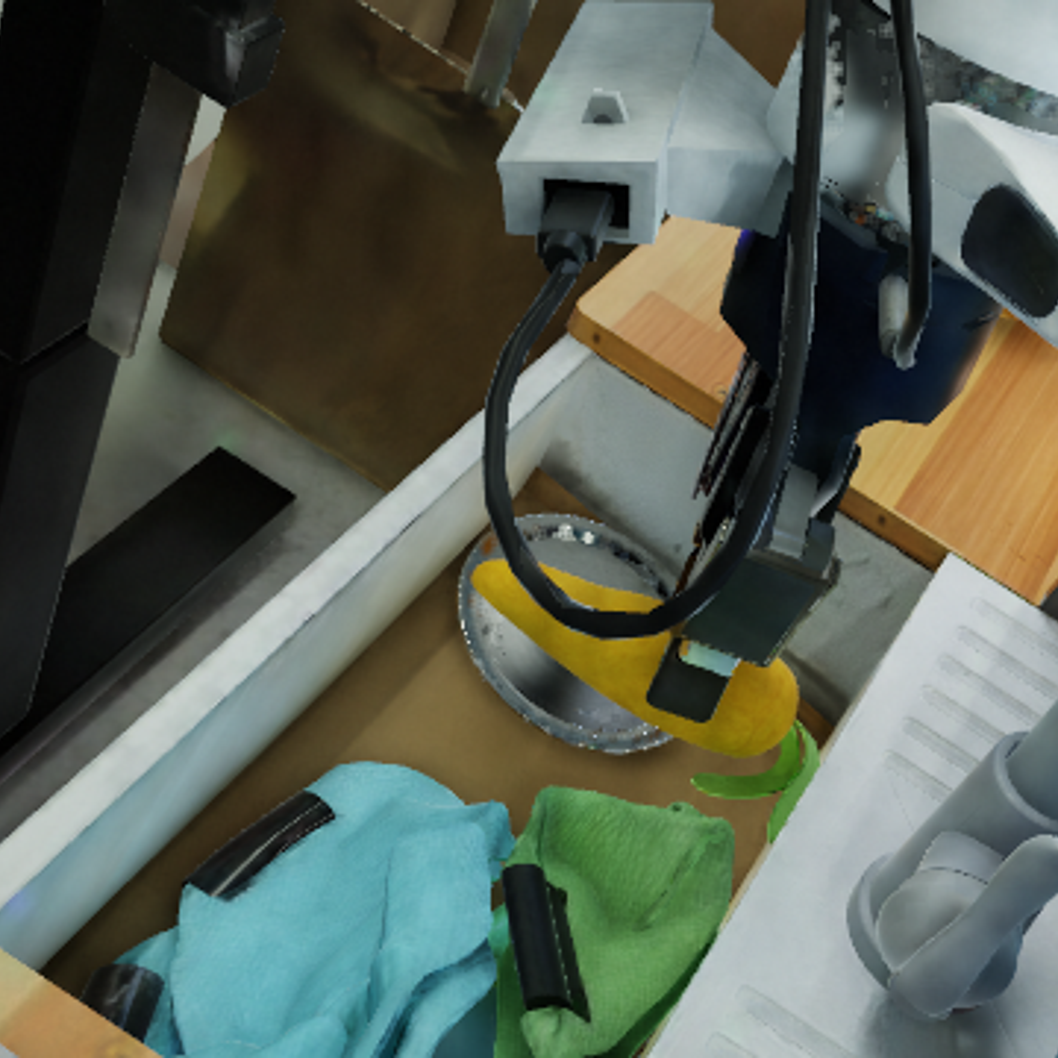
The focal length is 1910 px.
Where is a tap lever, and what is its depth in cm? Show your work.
Pixel: (953, 921)
Edge pixels: (969, 875), (1005, 991)
Size in pixels = √((1005 - 969)² + (991 - 875)²) = 121 px
Physical size ≈ 3.0 cm
Distance from the camera = focal length · physical size / size in pixels = 1910 · 3.0 / 121 = 47.4 cm
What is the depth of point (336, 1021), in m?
0.48
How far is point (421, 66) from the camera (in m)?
1.15
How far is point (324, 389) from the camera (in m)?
1.37
